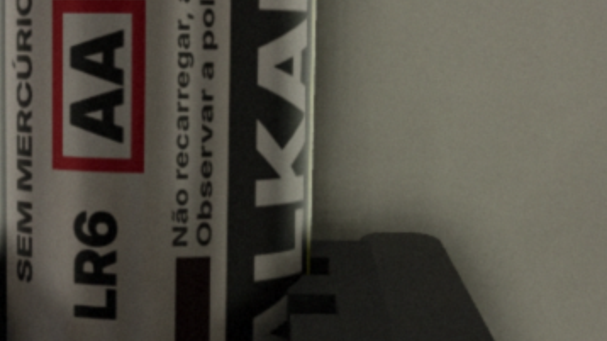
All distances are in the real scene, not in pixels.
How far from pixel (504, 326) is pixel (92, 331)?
0.034 meters.
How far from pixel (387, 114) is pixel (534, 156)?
0.009 meters.
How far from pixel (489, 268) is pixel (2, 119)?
0.035 meters.
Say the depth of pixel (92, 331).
0.058 meters.
